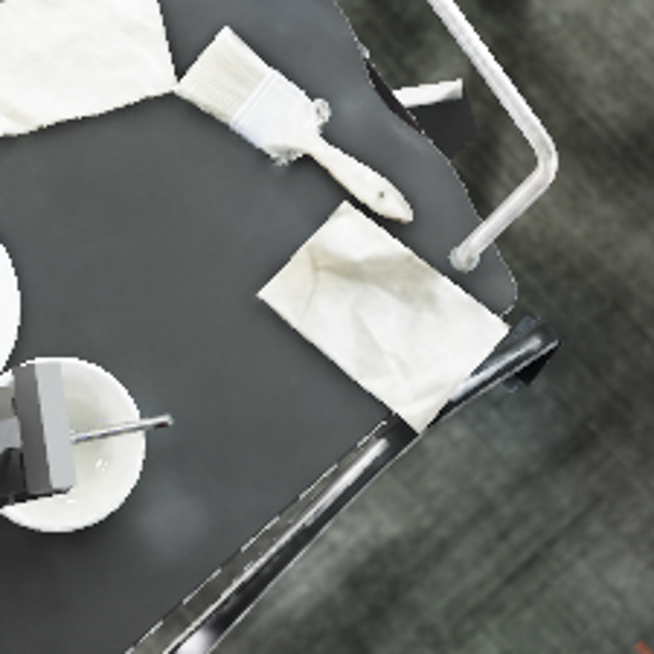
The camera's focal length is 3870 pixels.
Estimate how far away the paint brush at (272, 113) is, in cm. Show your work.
True size ≈ 20.9 cm
Endpoints: (197, 58), (412, 217)
Size in pixels = √((412 − 197)² + (217 − 58)²) = 267 px
Distance = focal length × true size ÷ size in pixels = 3870 × 20.9 ÷ 267 = 302.9 cm
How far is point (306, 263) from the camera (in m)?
2.994
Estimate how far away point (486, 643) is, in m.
3.612
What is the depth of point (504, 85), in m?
2.936
